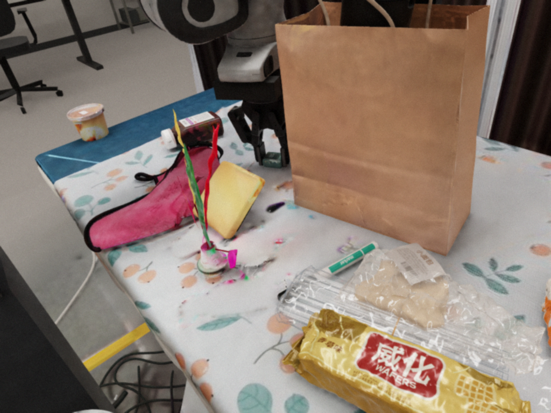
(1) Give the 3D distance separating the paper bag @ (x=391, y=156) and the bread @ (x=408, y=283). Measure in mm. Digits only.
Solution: 144
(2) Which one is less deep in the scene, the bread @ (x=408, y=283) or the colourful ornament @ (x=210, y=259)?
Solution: bread
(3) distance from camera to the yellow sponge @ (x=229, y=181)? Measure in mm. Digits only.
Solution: 547
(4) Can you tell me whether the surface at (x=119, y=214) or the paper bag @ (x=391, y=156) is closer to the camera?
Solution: paper bag @ (x=391, y=156)
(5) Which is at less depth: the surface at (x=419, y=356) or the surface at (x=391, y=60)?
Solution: surface at (x=419, y=356)
